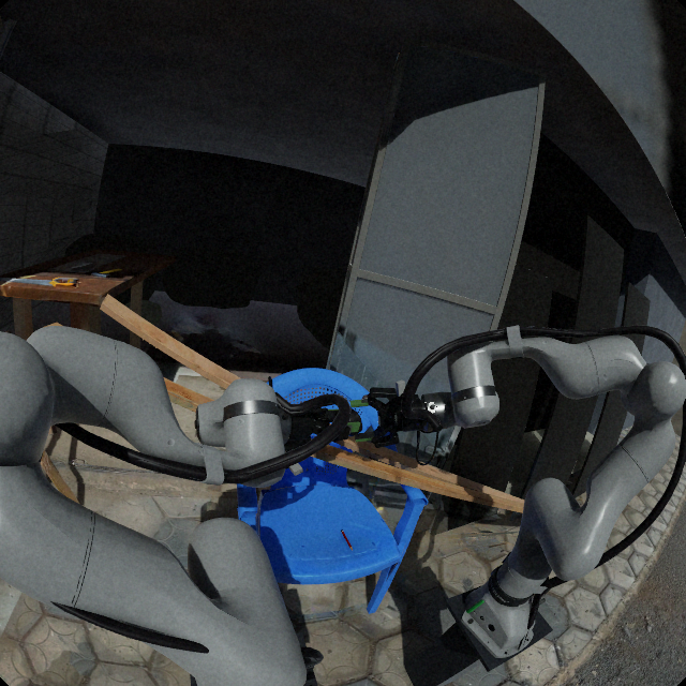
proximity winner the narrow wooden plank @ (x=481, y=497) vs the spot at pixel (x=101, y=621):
the spot at pixel (x=101, y=621)
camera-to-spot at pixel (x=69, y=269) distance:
1.34 m
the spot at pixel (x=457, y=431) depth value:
1.26 m
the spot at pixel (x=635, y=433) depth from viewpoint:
0.44 m
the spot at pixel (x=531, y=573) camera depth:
0.49 m
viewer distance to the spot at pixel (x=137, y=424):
0.32 m
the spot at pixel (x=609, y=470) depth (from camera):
0.44 m
